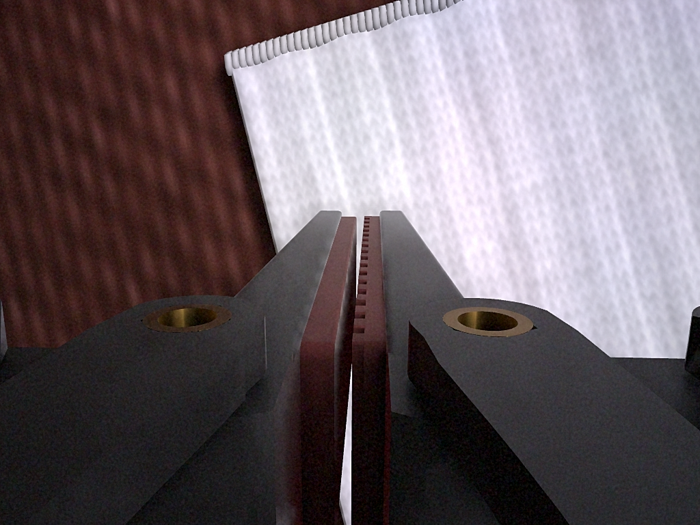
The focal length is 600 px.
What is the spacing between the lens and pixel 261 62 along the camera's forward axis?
149 millimetres

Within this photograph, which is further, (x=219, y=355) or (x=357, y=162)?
(x=357, y=162)

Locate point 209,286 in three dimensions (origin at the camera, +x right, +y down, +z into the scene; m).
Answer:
(-0.037, 0.006, 0.157)

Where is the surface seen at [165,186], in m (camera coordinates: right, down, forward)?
(-0.048, -0.020, 0.158)

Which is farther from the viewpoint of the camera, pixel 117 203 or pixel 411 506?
pixel 117 203

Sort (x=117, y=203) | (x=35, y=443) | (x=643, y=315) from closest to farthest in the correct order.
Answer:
(x=35, y=443) → (x=643, y=315) → (x=117, y=203)

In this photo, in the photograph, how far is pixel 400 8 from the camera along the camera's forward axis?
0.470 feet

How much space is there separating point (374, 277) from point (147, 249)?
0.102 meters

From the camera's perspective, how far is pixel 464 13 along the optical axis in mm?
142

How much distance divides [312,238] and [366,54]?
71 mm

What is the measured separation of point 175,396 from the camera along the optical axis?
3.0 cm

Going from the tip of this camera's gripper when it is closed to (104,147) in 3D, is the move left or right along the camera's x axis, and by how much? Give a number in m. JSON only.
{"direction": "left", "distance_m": 0.067}

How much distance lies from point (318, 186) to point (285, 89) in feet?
0.082

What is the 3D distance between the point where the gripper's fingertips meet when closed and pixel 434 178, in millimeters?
37

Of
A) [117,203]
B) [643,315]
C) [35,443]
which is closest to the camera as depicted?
[35,443]

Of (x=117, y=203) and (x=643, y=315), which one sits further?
(x=117, y=203)

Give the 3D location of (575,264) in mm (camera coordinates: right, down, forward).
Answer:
(53, 1, 140)

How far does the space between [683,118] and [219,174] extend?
0.112 metres

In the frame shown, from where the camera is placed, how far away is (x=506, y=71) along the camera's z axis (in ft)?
0.464

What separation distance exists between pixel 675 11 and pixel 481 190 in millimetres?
59

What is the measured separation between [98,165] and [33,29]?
0.041 metres

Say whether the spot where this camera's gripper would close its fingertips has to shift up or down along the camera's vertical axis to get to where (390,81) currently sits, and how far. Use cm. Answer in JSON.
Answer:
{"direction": "up", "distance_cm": 4.5}

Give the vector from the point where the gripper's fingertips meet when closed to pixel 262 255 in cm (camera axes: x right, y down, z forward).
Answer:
(-2.4, -0.3, 3.5)

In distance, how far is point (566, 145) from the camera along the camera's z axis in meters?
0.140

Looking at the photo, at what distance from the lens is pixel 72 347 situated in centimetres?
3.6

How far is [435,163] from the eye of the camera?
0.143 meters

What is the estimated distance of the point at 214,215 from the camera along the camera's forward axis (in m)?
0.156
